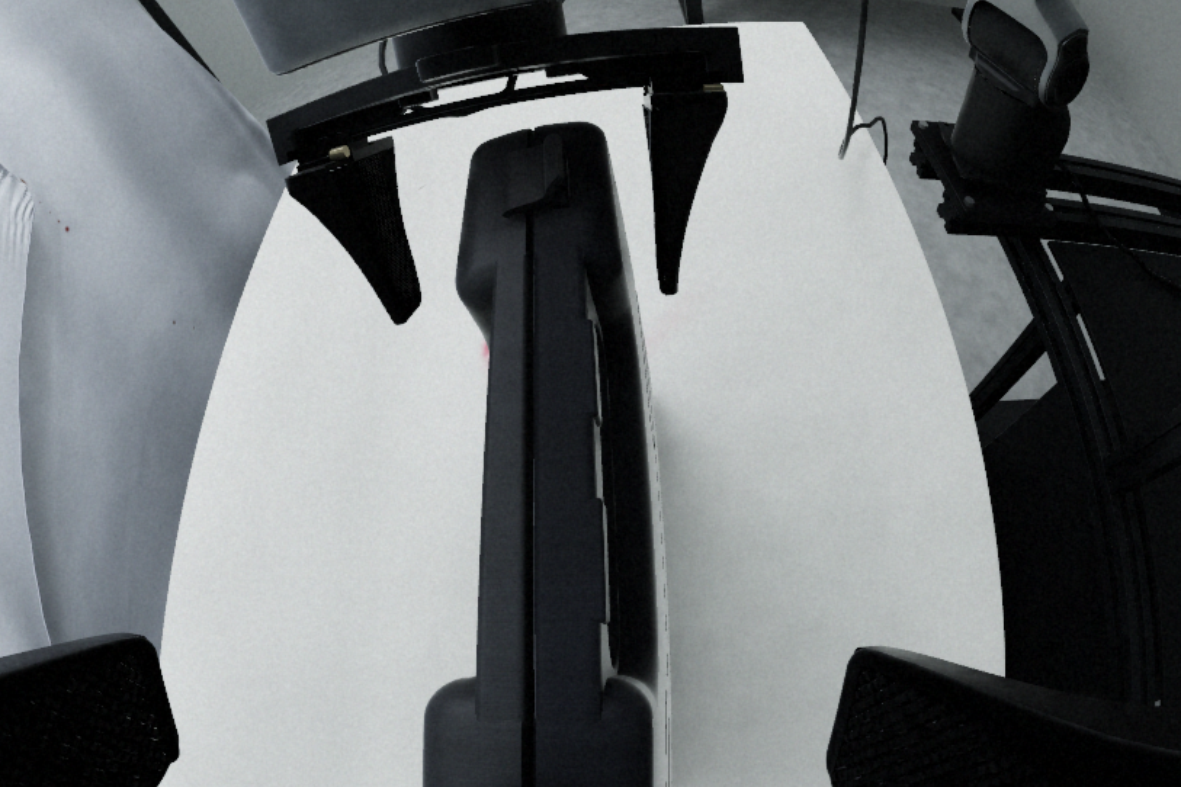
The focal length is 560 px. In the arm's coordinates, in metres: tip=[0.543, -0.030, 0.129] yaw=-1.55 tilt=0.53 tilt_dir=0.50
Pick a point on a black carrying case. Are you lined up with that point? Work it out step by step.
Black carrying case: pixel (575, 736)
Going straight down, the gripper lands at: (561, 715)
Offset right in the image: about 0.003 m
Offset up in the image: about -0.004 m
Image right, in the arm's axes = (cos(yaw), sin(yaw)) = (cos(-1.55), sin(-1.55)) = (0.021, -1.000)
Image up, in the arm's axes = (-sin(yaw), cos(yaw)) = (1.000, 0.021)
Move = offset right * image right + offset up * image up = 0.003 * (0.021, -1.000) + (-0.004) * (1.000, 0.021) = (-0.004, -0.003) m
Target = tip + move = (0.543, -0.030) + (-0.004, -0.003) = (0.539, -0.033) m
Length of the move = sqrt((-0.004)^2 + (-0.003)^2) = 0.005 m
Lined up (within 0.02 m)? 0.005 < 0.02, so yes
